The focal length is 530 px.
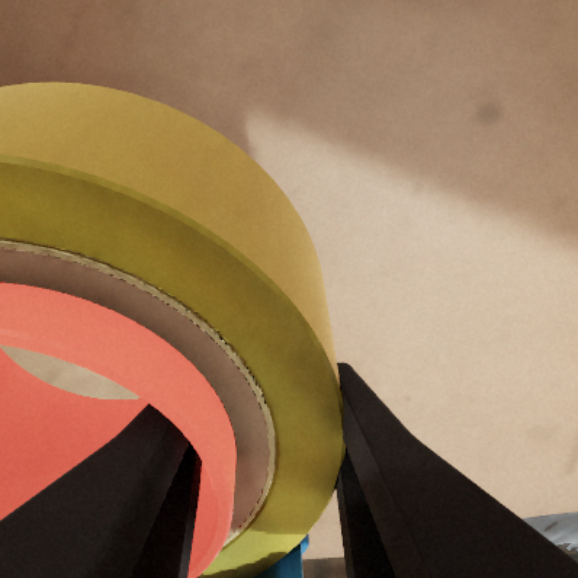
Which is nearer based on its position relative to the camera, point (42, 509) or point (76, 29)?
point (42, 509)

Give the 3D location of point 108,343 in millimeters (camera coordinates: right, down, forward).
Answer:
(-26, 8, 77)

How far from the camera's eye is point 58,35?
6.17 inches

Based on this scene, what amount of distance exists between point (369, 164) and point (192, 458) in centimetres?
11.9

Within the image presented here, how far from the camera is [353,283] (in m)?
0.21

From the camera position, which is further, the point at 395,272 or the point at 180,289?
the point at 395,272

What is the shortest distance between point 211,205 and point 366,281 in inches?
5.28

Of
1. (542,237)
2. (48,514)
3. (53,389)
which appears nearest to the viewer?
(48,514)

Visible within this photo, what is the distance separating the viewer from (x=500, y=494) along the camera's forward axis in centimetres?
28.2

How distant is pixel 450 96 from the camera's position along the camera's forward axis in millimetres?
172

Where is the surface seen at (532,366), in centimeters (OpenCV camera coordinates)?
(10.5, 3.3, 23.6)

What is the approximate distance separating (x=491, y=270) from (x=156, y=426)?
16.3 cm

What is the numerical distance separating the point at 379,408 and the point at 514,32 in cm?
13.4

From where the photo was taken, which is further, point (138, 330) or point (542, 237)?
point (542, 237)

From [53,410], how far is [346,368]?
0.09m

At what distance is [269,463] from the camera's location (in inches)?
4.05

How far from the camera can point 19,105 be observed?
0.289 ft

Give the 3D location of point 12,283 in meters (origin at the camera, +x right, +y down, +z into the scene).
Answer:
(-0.042, -0.001, 0.079)

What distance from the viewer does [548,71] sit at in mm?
169

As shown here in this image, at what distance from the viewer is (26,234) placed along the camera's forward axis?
0.245 feet

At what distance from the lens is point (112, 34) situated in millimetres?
157

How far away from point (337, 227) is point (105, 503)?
14.7 centimetres

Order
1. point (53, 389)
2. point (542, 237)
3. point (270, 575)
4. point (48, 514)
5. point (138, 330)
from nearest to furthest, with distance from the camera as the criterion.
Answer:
1. point (48, 514)
2. point (138, 330)
3. point (270, 575)
4. point (53, 389)
5. point (542, 237)
